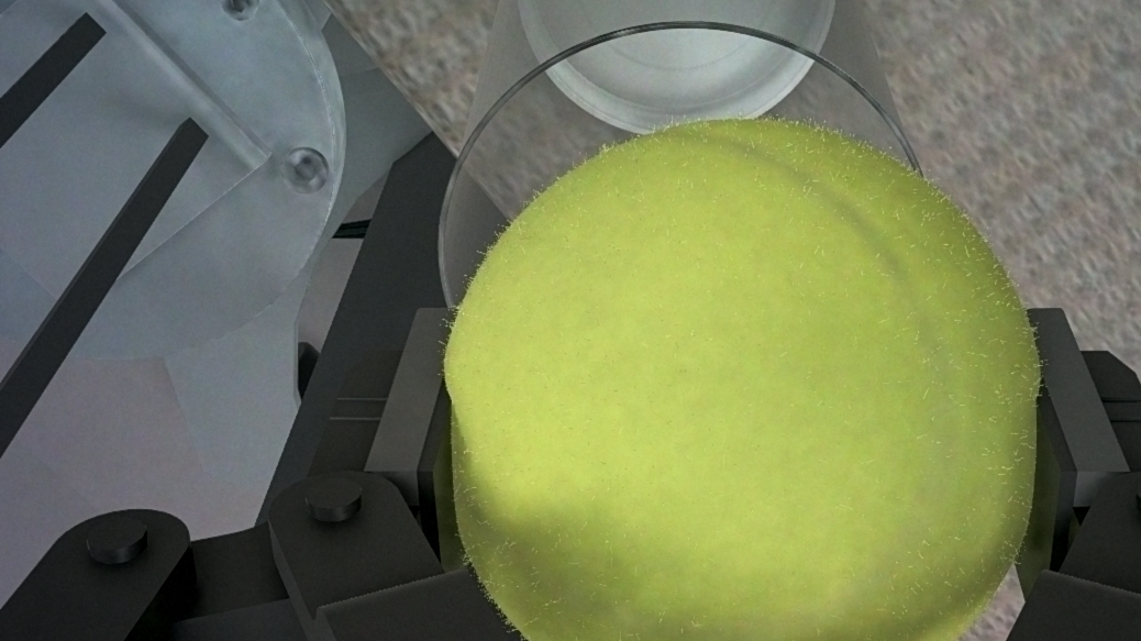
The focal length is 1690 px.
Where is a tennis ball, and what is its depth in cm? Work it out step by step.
Location: (851, 459)
Edge pixels: (446, 386), (1036, 431)
Apparent size = √((1036 − 446)² + (431 − 386)²) = 592 px
Real size ≈ 5.9 cm
Distance from the camera = focal length × real size ÷ apparent size = 1690 × 5.9 ÷ 592 = 16.8 cm
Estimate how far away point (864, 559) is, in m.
0.16
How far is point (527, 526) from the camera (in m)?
0.16
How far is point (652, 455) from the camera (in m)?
0.15
